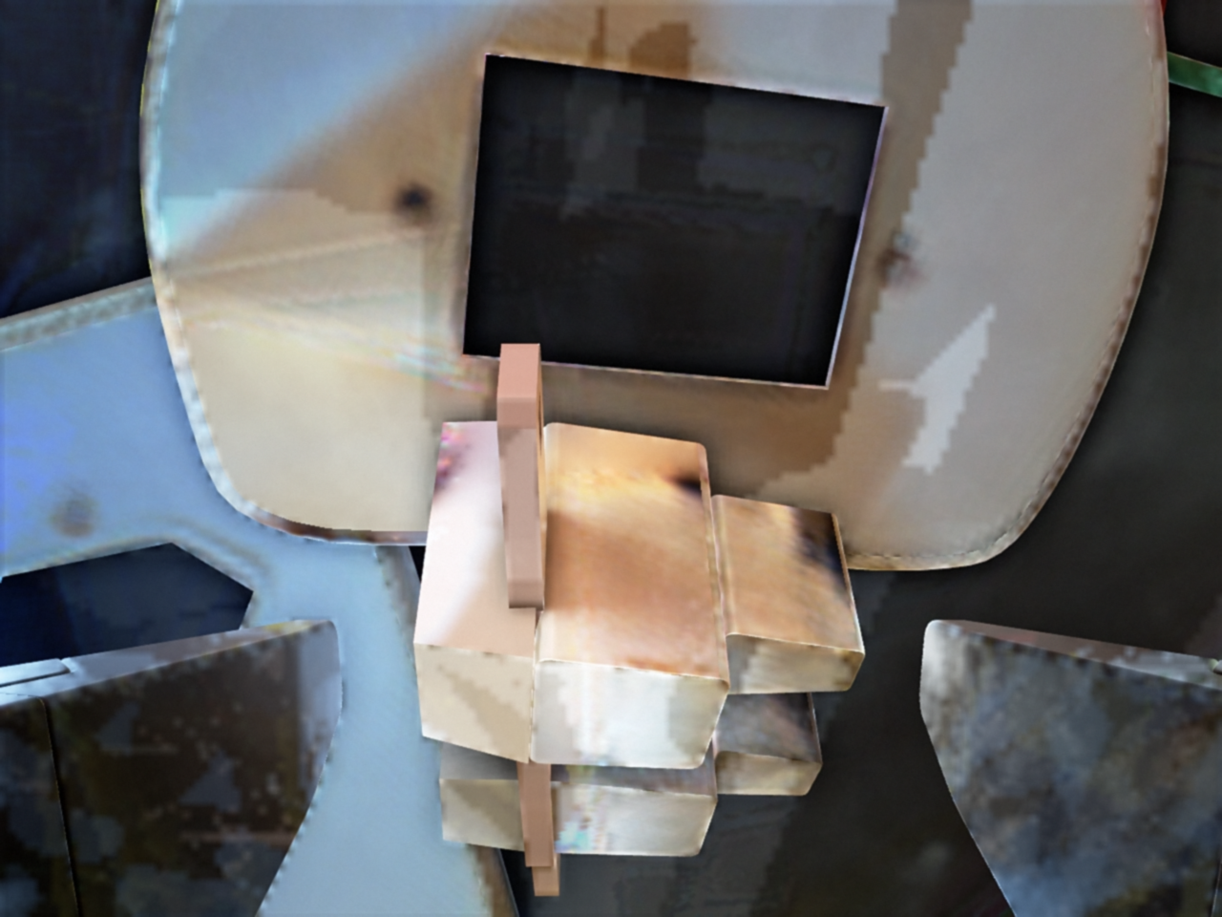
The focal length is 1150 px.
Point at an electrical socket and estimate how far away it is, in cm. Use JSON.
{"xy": [553, 645], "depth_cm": 11.3}
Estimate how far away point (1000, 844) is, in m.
0.102
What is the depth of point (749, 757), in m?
0.143
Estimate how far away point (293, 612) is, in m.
0.157
